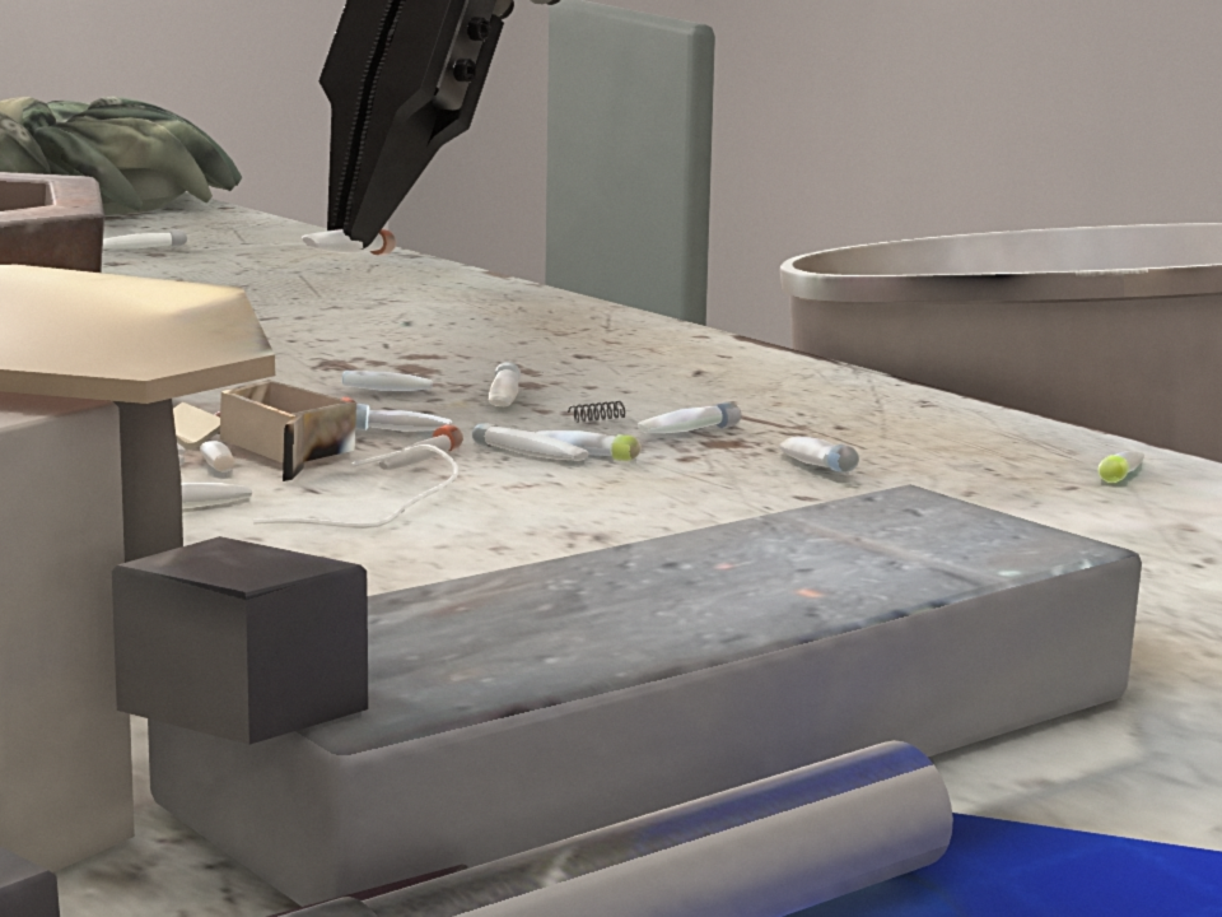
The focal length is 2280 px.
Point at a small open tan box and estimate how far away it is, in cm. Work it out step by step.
Pixel: (330, 431)
Endpoints: (220, 415), (353, 450)
Size in the image = √((353 − 220)² + (450 − 415)²) = 138 px
Actual size ≈ 3.1 cm
Depth = focal length × actual size / size in the image = 2280 × 3.1 / 138 = 51.2 cm
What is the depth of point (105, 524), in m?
0.297
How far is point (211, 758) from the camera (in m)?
0.302
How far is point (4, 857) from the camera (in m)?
0.250
